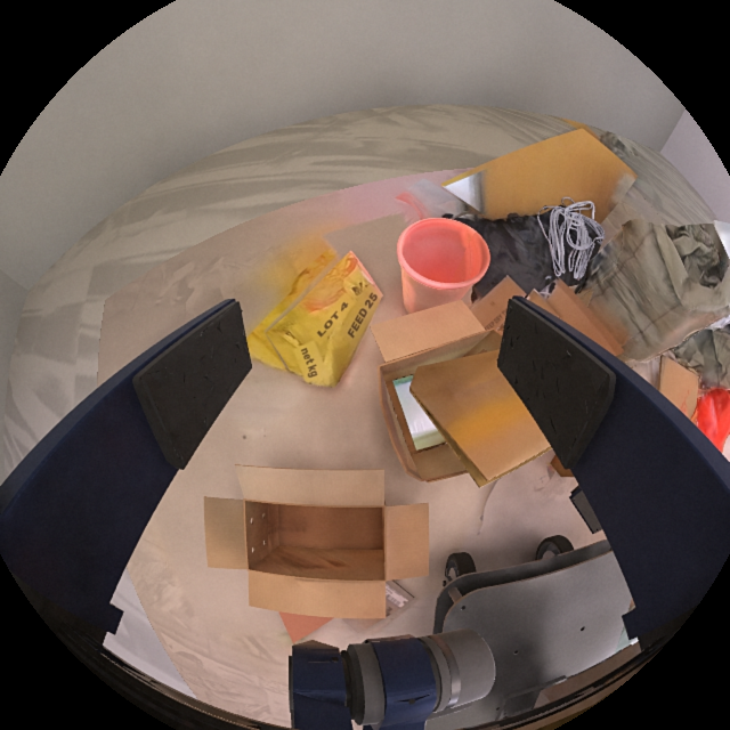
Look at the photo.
distance from the pink bucket at (429, 266) to the open brown box at (316, 546) is roughly 979 mm
Seen from the camera, pixel (308, 659) lies at a depth of 93 mm.
The distance from the camera to the pink bucket at (429, 266) comes out to 927 mm.
From the viewpoint of this photo, the open brown box at (316, 546) is 711 mm away.
